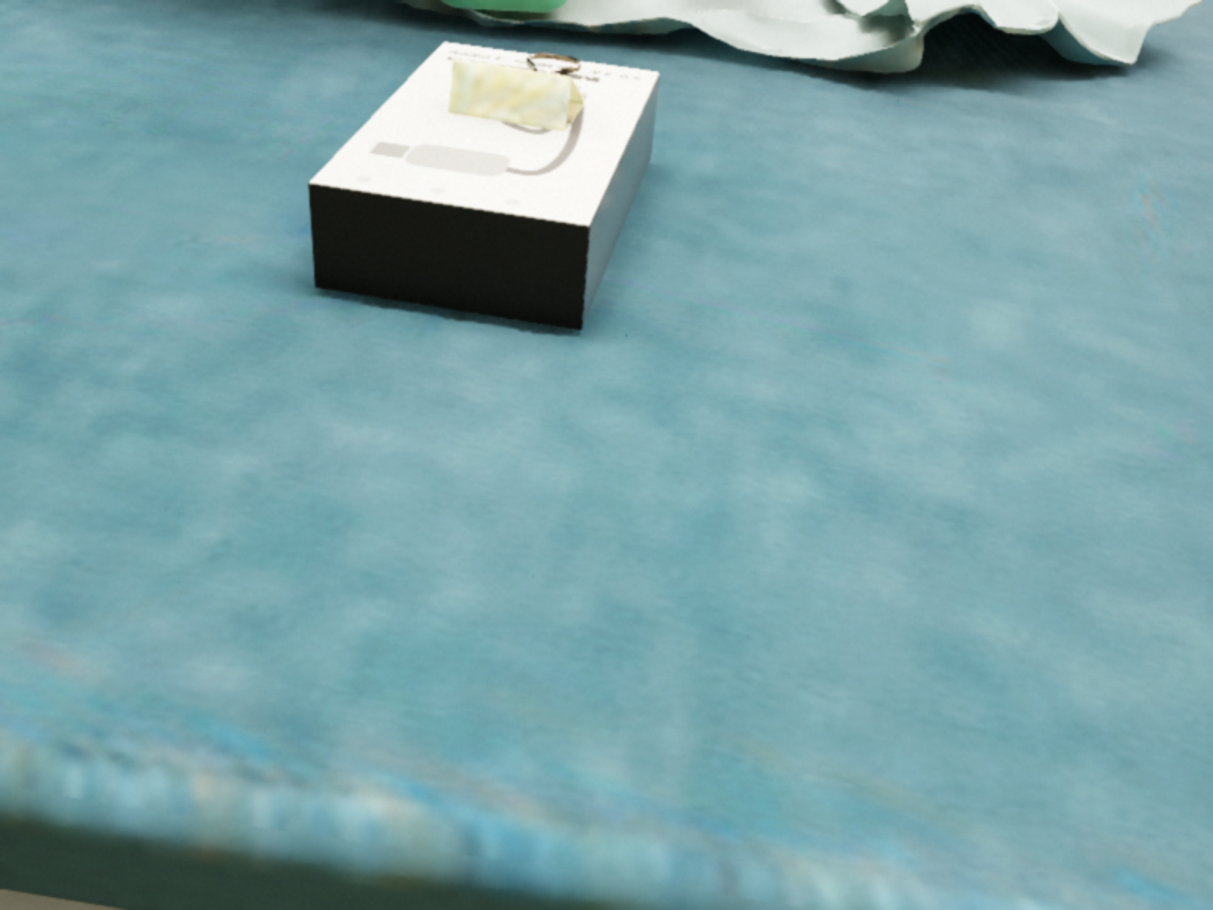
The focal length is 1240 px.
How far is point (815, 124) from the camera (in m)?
0.424
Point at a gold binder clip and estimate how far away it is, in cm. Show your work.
Location: (473, 95)
Edges: (452, 83), (584, 94)
Span in pixels = √((584 − 452)² + (94 − 83)²) = 132 px
Real span ≈ 3.6 cm
Distance from the camera = focal length × real span / span in pixels = 1240 × 3.6 / 132 = 33.8 cm
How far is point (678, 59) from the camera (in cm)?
46.8
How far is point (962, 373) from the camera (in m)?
0.297
